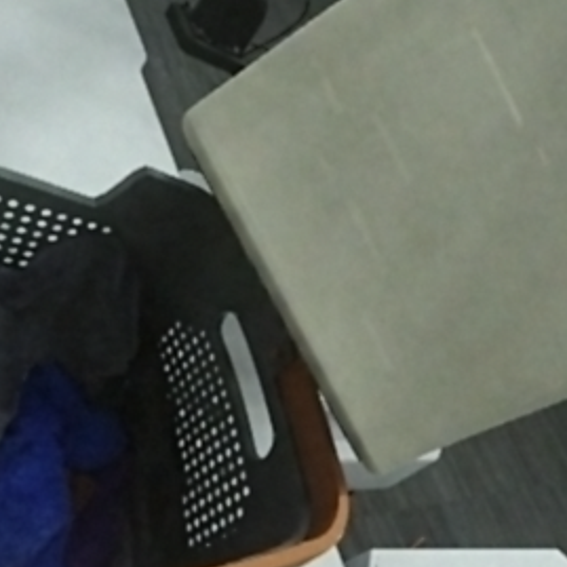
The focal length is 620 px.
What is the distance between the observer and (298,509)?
345mm

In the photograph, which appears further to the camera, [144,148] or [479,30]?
[144,148]

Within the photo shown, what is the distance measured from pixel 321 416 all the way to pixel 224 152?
6.31 inches

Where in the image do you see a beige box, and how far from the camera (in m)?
[452, 294], 0.302 m

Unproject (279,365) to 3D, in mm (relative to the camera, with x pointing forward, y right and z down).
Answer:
(397, -3, 55)

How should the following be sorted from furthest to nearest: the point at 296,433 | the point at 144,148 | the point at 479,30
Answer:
the point at 144,148, the point at 296,433, the point at 479,30

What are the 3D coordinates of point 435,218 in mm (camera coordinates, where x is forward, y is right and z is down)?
(299, 69, -27)

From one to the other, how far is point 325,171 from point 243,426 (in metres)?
0.187

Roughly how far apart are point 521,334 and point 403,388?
61 mm

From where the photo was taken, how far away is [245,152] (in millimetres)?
302

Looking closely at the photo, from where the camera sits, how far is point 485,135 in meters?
0.294

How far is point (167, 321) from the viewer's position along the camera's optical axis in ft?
1.580

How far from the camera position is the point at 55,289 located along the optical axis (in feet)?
1.341

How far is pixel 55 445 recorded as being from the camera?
362mm

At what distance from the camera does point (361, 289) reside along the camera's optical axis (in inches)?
12.01

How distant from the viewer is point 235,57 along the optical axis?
106.0 centimetres

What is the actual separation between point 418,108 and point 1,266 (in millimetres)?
280

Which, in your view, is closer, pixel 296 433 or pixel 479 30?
pixel 479 30
